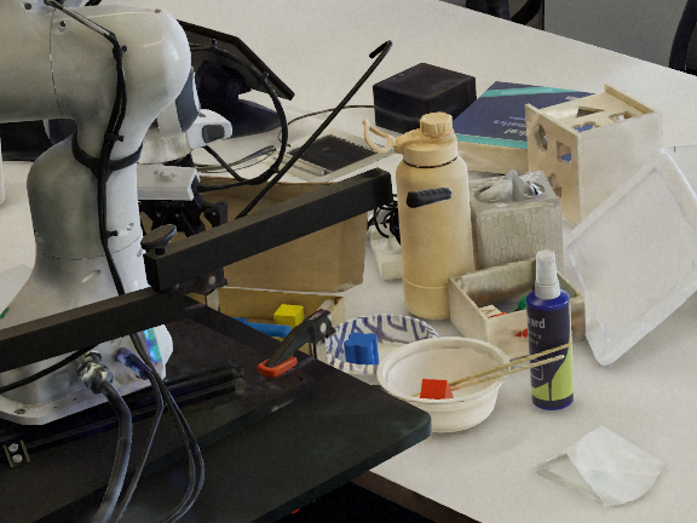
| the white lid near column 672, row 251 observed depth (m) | 2.57 |
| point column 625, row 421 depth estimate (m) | 2.41 |
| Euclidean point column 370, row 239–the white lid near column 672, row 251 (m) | 0.48 |
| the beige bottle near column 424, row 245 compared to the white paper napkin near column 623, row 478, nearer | white paper napkin |
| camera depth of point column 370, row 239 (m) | 2.87 |
